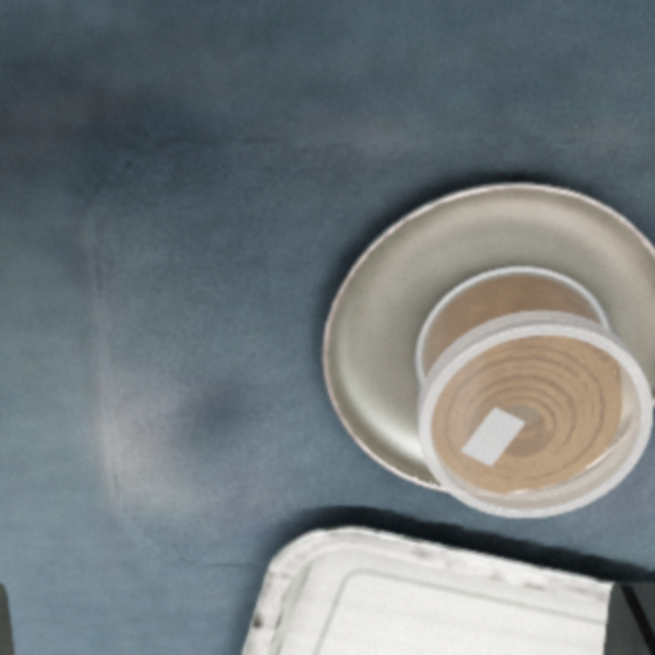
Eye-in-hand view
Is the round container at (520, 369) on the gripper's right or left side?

Right!

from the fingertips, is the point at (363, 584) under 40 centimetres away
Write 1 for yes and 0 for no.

1

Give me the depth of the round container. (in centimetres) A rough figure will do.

Maybe 35 centimetres.

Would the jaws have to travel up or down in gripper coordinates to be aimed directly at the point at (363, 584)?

In the tool frame, the vertical direction toward the point at (363, 584) is down.

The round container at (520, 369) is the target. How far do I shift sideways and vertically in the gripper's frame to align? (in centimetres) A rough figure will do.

It's 7 centimetres to the right and 4 centimetres down.

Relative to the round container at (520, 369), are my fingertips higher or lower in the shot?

In the shot, the fingertips appear lower than the round container at (520, 369).

